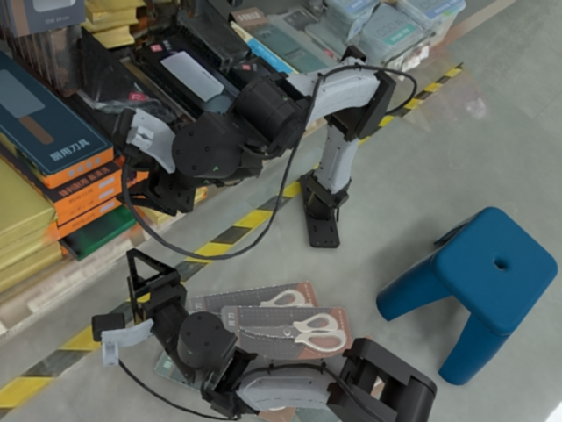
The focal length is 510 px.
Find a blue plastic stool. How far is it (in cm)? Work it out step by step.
Location: (500, 251)
Edges: (434, 251), (512, 332)
Span in the image = √((512 - 434)² + (332 - 251)²) = 112 px
Actual span ≈ 21.0 cm
Depth = focal length × actual span / span in the image = 510 × 21.0 / 112 = 95.6 cm
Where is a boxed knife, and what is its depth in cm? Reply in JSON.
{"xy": [76, 243], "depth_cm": 78.5}
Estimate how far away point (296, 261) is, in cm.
111.2
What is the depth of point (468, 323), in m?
0.979
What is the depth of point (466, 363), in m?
1.021
